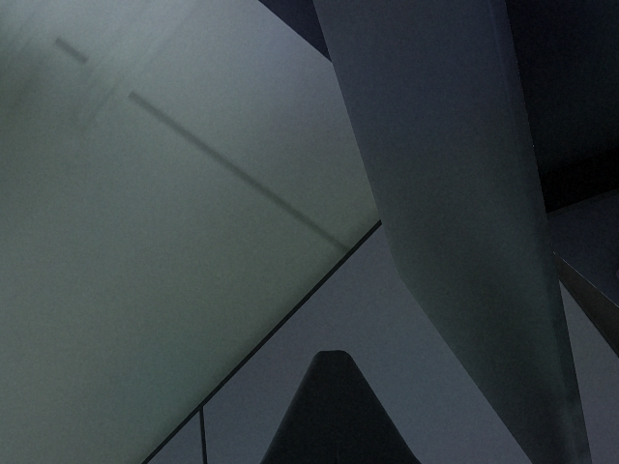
Of the point at (x=85, y=255) and the point at (x=498, y=463), nearest the camera position is the point at (x=498, y=463).
Comparing the point at (x=571, y=11) with the point at (x=216, y=297), the object at greater depth is the point at (x=216, y=297).
From where the picture was taken, the point at (x=195, y=8) is about 96.0 centimeters away.
